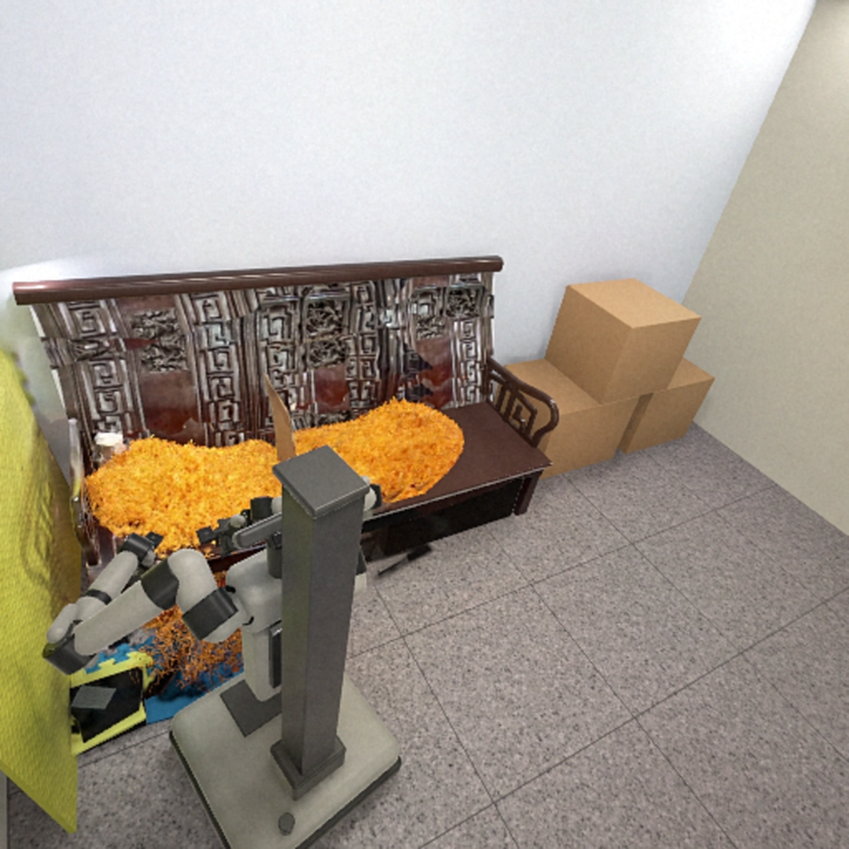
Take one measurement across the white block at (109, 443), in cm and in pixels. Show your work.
Real span ≈ 12.4 cm
Edge pixels: (91, 455), (122, 436)
Span in pixels = sqrt((122 - 91)^2 + (455 - 436)^2) = 36 px
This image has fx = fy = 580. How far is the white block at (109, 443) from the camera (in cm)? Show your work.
Distance = focal length * real span / span in pixels = 580 * 12.4 / 36 = 199.8 cm
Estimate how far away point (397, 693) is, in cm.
193.9
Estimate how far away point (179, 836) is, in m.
1.541
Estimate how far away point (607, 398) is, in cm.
279.1
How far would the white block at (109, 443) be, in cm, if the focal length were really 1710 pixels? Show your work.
Distance = focal length * real span / span in pixels = 1710 * 12.4 / 36 = 589.0 cm
